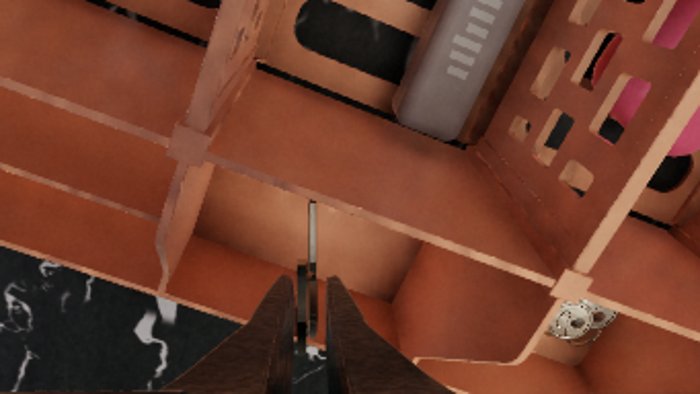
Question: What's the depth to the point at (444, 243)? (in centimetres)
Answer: It's 11.8 cm away.

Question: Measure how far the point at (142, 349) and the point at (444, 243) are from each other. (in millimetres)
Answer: Best guess: 161 mm.

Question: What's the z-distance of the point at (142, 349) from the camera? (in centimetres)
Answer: Close to 23.1 cm.

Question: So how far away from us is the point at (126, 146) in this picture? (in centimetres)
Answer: 17.4 cm.

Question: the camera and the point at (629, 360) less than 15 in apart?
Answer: Yes

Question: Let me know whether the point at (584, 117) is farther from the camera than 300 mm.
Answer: No

